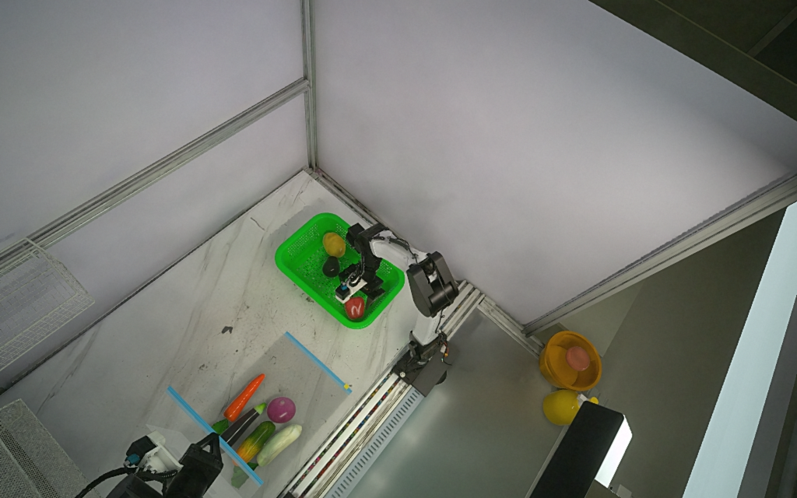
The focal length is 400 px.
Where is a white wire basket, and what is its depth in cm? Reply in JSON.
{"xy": [48, 254], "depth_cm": 87.2}
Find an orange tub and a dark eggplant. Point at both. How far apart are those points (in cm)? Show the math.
Orange tub: pixel (567, 357), depth ≈ 123.1 cm
Dark eggplant: pixel (235, 428), depth ≈ 105.8 cm
Offset in the image plane ≈ 94.9 cm
Depth offset = 123.1 - 105.8 = 17.3 cm
Total distance = √(offset in the image plane² + depth offset²) = √(94.9² + 17.3²) = 96.5 cm
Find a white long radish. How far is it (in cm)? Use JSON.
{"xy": [275, 450], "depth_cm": 104.6}
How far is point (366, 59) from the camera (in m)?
1.008
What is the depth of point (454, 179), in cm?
108.9
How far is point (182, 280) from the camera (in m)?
1.254
